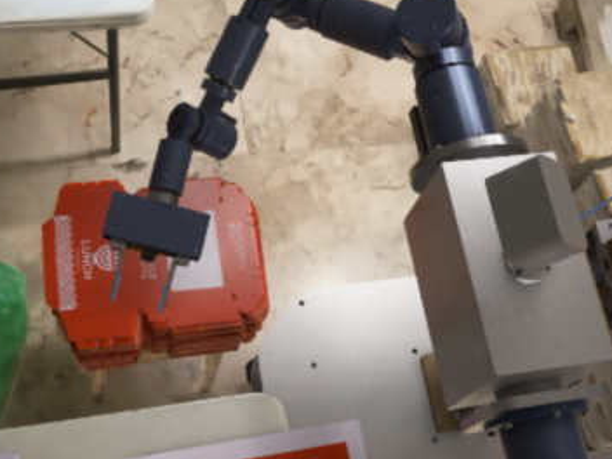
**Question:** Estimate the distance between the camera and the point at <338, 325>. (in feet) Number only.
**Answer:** 6.9

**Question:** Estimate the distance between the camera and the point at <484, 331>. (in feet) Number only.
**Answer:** 4.0

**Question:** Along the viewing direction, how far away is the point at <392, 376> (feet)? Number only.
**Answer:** 6.9

